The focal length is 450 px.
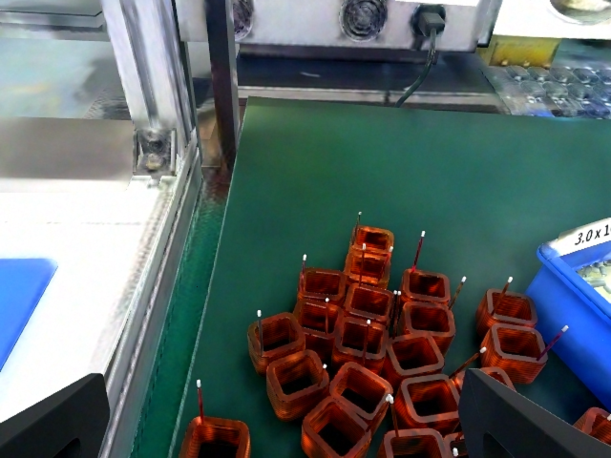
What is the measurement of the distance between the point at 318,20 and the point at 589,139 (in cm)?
34.3

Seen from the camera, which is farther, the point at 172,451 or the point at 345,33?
the point at 345,33

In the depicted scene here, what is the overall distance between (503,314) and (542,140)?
0.26m

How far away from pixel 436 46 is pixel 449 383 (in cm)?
48.3

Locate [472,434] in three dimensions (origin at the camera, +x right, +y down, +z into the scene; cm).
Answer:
(3.9, 4.8, 10.4)

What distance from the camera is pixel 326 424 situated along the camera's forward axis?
240 mm

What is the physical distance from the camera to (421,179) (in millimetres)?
410

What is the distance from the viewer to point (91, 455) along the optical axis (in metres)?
0.10

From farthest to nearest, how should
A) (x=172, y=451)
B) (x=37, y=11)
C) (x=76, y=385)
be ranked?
(x=37, y=11)
(x=172, y=451)
(x=76, y=385)

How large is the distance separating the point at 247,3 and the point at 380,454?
51.7 centimetres

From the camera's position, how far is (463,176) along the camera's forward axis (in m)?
0.42

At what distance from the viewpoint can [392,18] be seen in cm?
56.0

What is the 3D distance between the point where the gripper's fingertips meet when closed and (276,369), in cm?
13.4

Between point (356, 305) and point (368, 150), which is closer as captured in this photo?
point (356, 305)

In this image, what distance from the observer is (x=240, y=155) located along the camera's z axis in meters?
0.43

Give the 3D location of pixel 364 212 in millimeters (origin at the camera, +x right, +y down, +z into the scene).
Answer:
(49, -14, 372)

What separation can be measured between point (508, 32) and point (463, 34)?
99 mm

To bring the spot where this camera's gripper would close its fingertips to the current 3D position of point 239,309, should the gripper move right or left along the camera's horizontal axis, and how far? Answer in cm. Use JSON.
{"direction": "left", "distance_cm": 3.8}

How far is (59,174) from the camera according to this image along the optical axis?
39.9cm

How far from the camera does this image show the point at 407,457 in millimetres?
229

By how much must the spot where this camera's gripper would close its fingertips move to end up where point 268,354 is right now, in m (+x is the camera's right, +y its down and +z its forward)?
(-0.015, 0.028, 0.132)

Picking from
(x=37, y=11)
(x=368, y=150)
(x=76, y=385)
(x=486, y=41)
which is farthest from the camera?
(x=37, y=11)

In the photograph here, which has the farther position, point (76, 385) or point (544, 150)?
point (544, 150)

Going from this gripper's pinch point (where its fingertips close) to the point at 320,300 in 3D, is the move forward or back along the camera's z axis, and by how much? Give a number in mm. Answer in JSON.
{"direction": "forward", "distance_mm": 164}

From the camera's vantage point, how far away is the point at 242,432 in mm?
212

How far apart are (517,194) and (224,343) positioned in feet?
0.95

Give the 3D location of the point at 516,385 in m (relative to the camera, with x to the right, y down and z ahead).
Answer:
(0.124, 0.092, 0.261)
